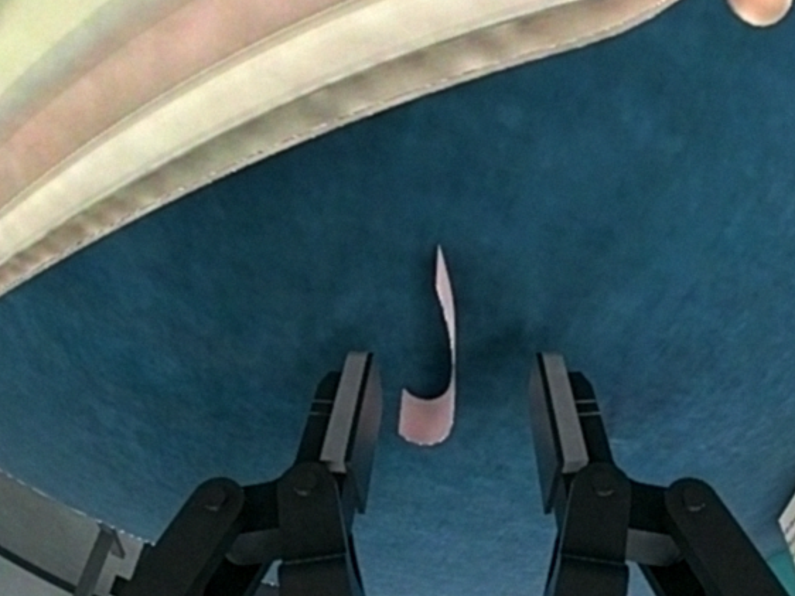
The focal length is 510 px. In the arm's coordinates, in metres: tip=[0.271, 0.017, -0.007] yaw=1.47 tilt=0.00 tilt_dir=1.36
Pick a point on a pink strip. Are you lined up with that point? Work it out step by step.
Pink strip: at (433, 429)
Where the gripper would land: (454, 338)
Error right in the picture ≈ -0.006 m
Error up in the picture ≈ -0.026 m
Picture right, in the arm's axes = (cos(yaw), sin(yaw)) = (cos(1.47), sin(1.47)) = (0.101, 0.995)
Picture up, in the arm's axes = (-sin(yaw), cos(yaw)) = (-0.995, 0.101)
Move = error right · picture right + error up · picture up = -0.006 · (0.101, 0.995) + (-0.026) · (-0.995, 0.101) = (0.025, -0.009) m
Target = tip + move = (0.271, 0.017) + (0.025, -0.009) = (0.296, 0.008) m
Distance to move = √(0.025² + (-0.009)²) = 0.027 m
Lined up (within 0.02 m)? 0.027 ≥ 0.02, so no
